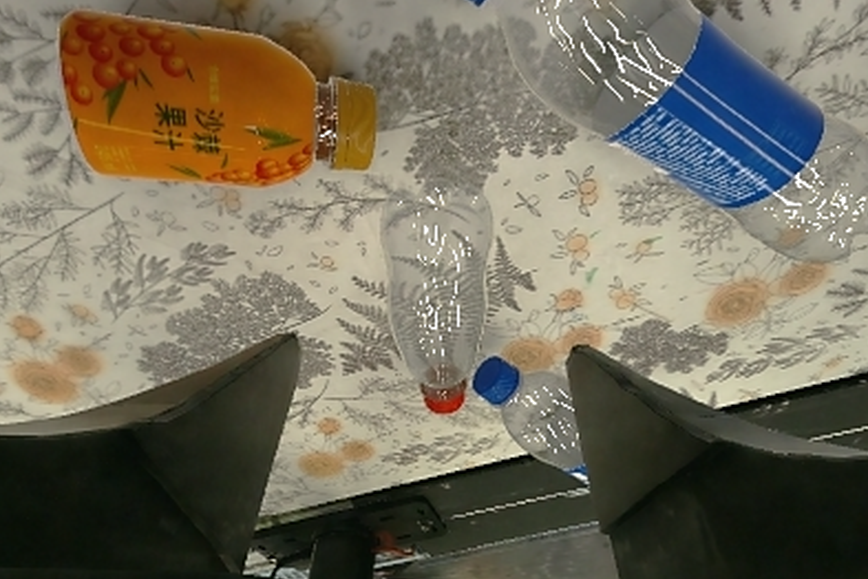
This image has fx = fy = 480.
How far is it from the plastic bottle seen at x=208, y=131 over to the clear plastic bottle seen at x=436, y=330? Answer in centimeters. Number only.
14.0
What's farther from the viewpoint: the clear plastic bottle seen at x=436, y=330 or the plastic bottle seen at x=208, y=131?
clear plastic bottle
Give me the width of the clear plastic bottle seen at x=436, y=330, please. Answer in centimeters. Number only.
5.3
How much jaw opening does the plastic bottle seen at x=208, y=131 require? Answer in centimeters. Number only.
6.2
